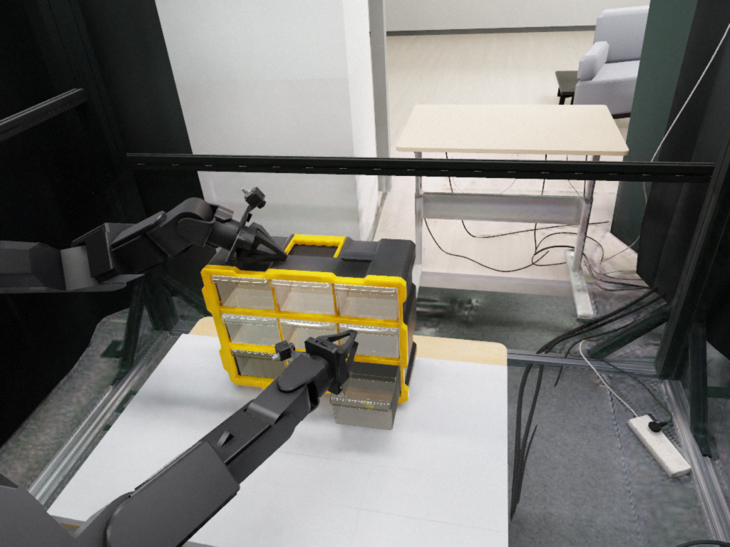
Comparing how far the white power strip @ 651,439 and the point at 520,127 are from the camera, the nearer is the white power strip @ 651,439.
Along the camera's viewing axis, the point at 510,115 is 2.3 m out.
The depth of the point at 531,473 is 1.7 m.
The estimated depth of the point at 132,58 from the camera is 1.8 m.
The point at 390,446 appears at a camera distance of 1.0 m.
